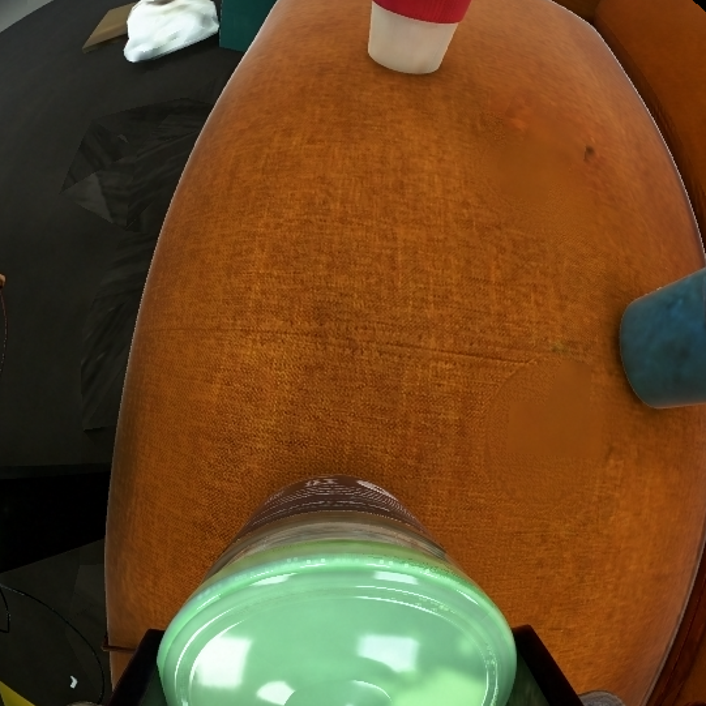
Question: Say the move that gets the fingers lined up with the blue mug. Measure in cm. A rough figure will do.
Answer: Right: 20 cm, then up: 8 cm

Question: Tell me whether the jaws would still fall short of the blue mug once pushed 10 cm along their axis. (Y/N)
Answer: N

